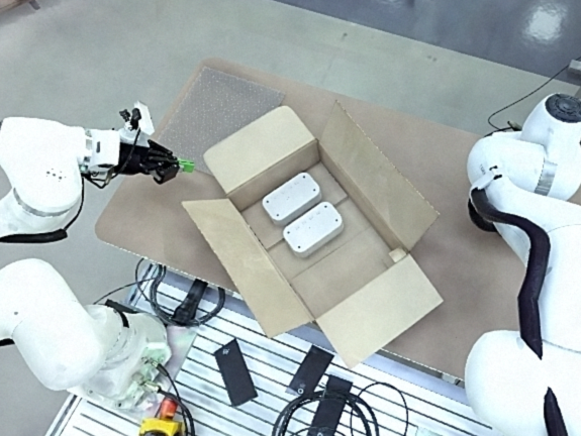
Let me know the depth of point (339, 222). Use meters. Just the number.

1.016

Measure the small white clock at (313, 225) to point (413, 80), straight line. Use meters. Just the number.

1.538

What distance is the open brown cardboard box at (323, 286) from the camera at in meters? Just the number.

1.013

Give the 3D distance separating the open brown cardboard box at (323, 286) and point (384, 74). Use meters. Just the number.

1.618

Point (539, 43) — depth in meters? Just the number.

2.195

